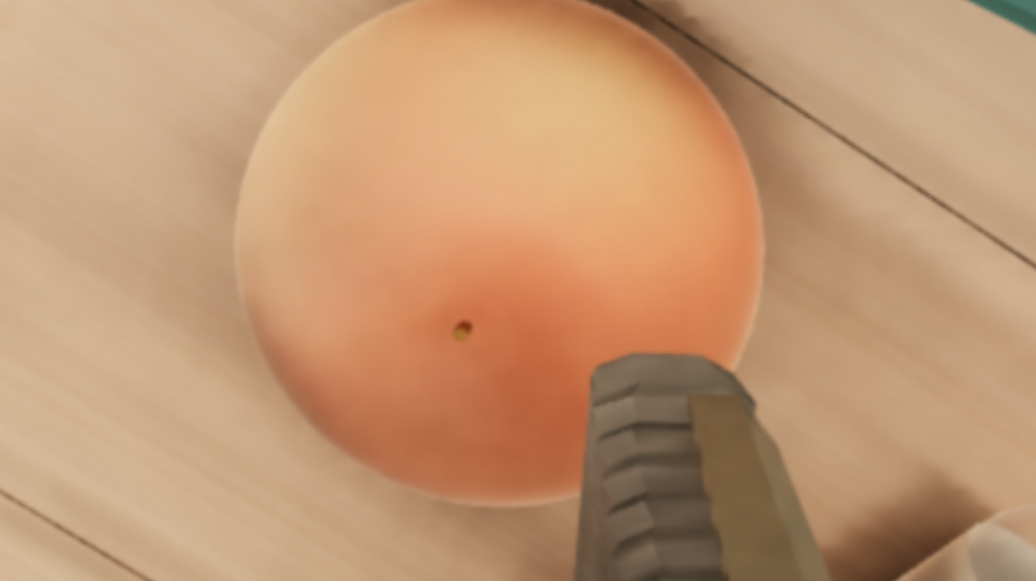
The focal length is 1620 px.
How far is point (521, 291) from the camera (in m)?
0.197
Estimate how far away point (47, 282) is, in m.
0.283
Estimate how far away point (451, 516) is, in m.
0.290
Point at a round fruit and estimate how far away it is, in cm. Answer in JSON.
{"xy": [540, 177], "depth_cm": 19.0}
